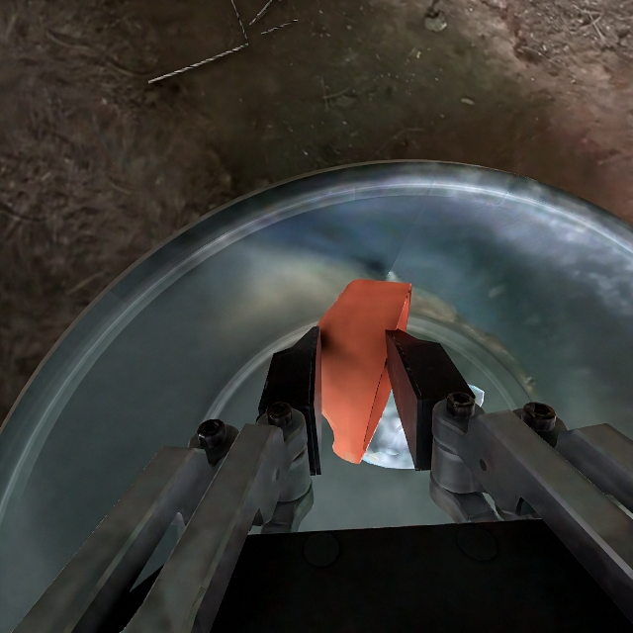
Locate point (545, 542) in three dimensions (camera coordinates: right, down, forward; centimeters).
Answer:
(2.9, 2.8, 4.5)

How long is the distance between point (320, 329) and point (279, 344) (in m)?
0.146

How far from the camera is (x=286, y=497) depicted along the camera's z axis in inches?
2.88

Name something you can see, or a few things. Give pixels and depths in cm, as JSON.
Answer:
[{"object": "orange-red wrapper", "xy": [358, 354], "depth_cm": 12.5}]

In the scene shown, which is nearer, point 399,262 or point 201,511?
point 201,511

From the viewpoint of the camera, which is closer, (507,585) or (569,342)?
(507,585)

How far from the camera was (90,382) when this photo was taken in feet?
0.523

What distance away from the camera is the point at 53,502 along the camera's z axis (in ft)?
0.541

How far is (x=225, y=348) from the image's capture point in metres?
0.238

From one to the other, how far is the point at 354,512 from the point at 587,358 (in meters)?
0.204

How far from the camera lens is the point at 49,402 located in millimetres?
148

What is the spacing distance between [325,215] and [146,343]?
0.109 meters

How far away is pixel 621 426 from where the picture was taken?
0.249 m

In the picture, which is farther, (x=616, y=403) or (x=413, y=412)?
(x=616, y=403)

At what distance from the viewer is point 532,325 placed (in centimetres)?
25.5

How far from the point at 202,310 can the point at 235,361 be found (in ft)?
0.262

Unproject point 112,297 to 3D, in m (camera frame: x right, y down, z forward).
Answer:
(-0.087, -0.008, 0.153)

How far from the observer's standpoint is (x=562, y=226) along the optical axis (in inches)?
7.53
